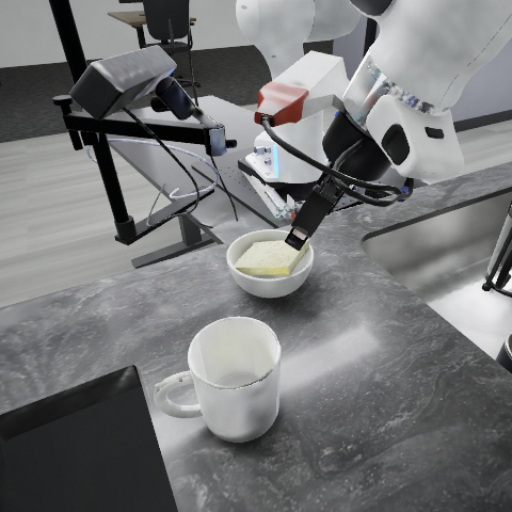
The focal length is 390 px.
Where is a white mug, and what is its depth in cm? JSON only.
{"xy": [228, 371], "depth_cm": 41.2}
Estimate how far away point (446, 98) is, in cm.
31.4
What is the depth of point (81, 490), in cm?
65.7
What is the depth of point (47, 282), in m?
1.811
